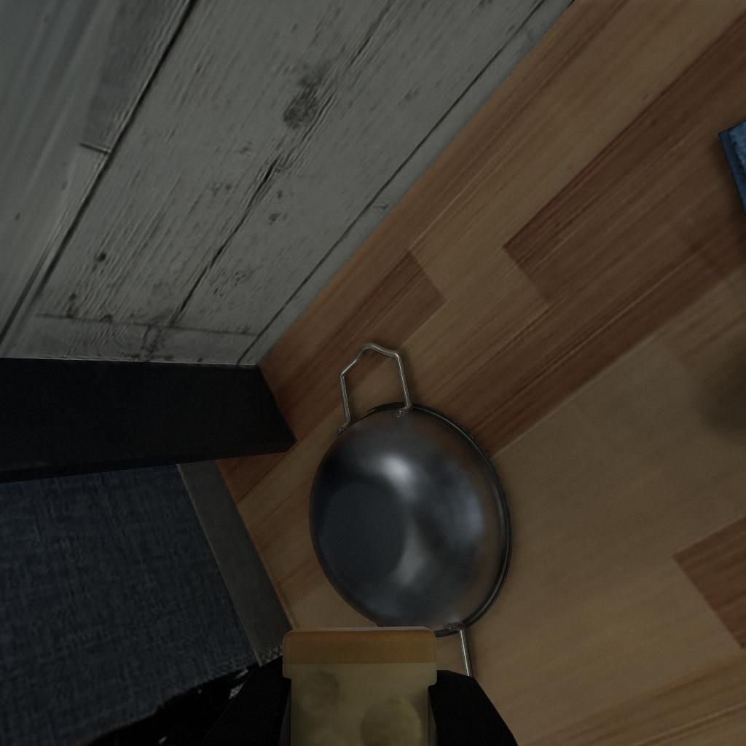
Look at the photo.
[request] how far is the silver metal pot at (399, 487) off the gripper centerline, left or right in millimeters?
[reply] Right: 12 mm.
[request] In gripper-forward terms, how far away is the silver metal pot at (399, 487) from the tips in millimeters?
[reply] 65 mm.
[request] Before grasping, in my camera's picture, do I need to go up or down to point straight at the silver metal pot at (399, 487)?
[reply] Up.
